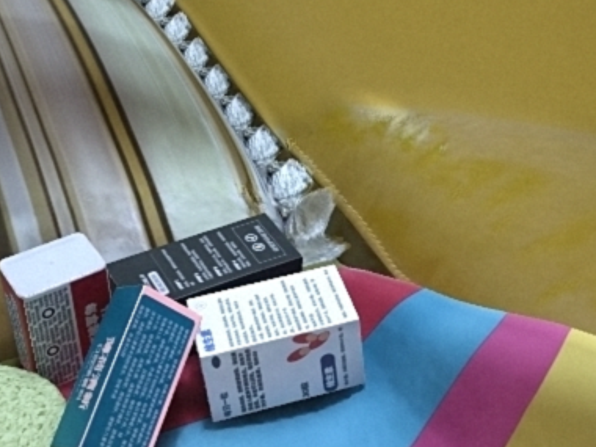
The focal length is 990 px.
- What depth does the camera see the teal box at (154, 344) at? Report lengths in inches. Digits only.
= 15.5
- Which of the two, the white medicine box at (290, 334) or the spot at pixel (243, 79), is further from the camera?
= spot at pixel (243, 79)
- The spot at pixel (287, 250) vs the spot at pixel (130, 69): is the first one farther from the camera?
= No
- How far are the teal box at (154, 344) and the spot at pixel (204, 143) from each other? Report lengths in inches. Digits only.
= 7.0
- Distance of the spot at pixel (563, 436) from the lens? Report lengths in inches. Digits only.
= 13.0
